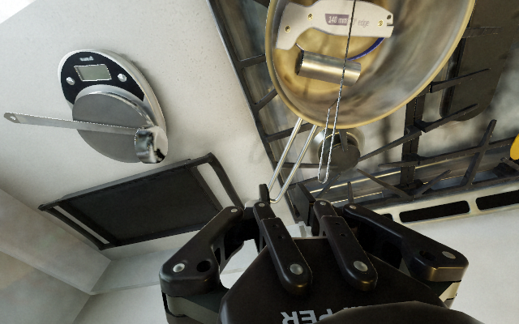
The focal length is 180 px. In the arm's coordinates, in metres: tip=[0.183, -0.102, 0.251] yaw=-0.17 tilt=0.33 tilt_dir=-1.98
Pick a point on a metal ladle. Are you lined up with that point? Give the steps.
Metal ladle: at (147, 151)
Where the gripper would land: (271, 108)
Error right in the picture: about -0.198 m
Error up in the picture: about -0.032 m
Picture right, in the arm's axes = (cos(yaw), sin(yaw)) = (cos(-0.17), sin(-0.17)) = (0.986, -0.169)
Picture up, in the arm's axes = (-sin(yaw), cos(yaw)) = (0.169, 0.986)
Move = error right * picture right + error up * picture up = -0.198 * (0.986, -0.169) + (-0.032) * (0.169, 0.986) = (-0.201, 0.002) m
Goal = tip + move = (0.183, -0.102) + (-0.201, 0.002) = (-0.018, -0.100) m
Length of the move = sqrt((-0.201)^2 + 0.002^2) = 0.201 m
Lined up (within 0.02 m)? 0.201 >= 0.02, so no
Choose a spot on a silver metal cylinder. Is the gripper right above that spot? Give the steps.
Silver metal cylinder: at (313, 70)
Where the gripper would land: (271, 108)
Error right in the picture: about 0.045 m
Error up in the picture: about 0.087 m
Picture right, in the arm's axes = (cos(yaw), sin(yaw)) = (cos(-0.17), sin(-0.17)) = (0.986, -0.169)
Picture up, in the arm's axes = (-sin(yaw), cos(yaw)) = (0.169, 0.986)
Move = error right * picture right + error up * picture up = 0.045 * (0.986, -0.169) + 0.087 * (0.169, 0.986) = (0.059, 0.078) m
Goal = tip + move = (0.183, -0.102) + (0.059, 0.078) = (0.242, -0.024) m
Length of the move = sqrt(0.059^2 + 0.078^2) = 0.098 m
Lined up (within 0.02 m)? 0.098 >= 0.02, so no
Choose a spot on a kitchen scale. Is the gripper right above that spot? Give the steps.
Kitchen scale: at (96, 83)
Where the gripper would land: (271, 108)
Error right in the picture: about -0.302 m
Error up in the picture: about 0.047 m
Picture right, in the arm's axes = (cos(yaw), sin(yaw)) = (cos(-0.17), sin(-0.17)) = (0.986, -0.169)
Picture up, in the arm's axes = (-sin(yaw), cos(yaw)) = (0.169, 0.986)
Move = error right * picture right + error up * picture up = -0.302 * (0.986, -0.169) + 0.047 * (0.169, 0.986) = (-0.290, 0.097) m
Goal = tip + move = (0.183, -0.102) + (-0.290, 0.097) = (-0.107, -0.005) m
Length of the move = sqrt((-0.290)^2 + 0.097^2) = 0.306 m
Lined up (within 0.02 m)? 0.306 >= 0.02, so no
